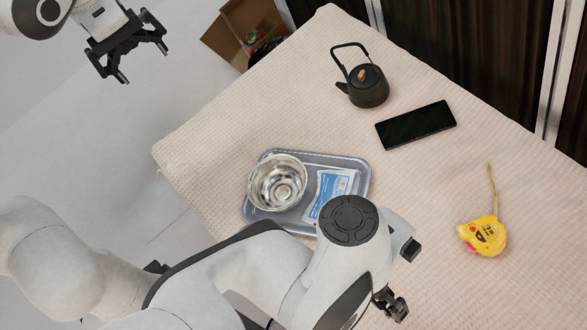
Operator: The yellow tape measure at pixel <485, 232> — depth (inches)? Leave out the unit.
Robot: 38.6
Operator: dist the black teapot at pixel <369, 98> to the black smartphone at pixel <389, 129> (inches)? Leave out the unit.
Robot: 3.3
Operator: Does the camera see the point at <568, 204> from a shorter distance than the steel bowl at pixel <284, 186>?
Robot: yep
Operator: Depth to the black smartphone at pixel <389, 129>, please. I need it in inches. Leave out the unit.
Robot: 46.0
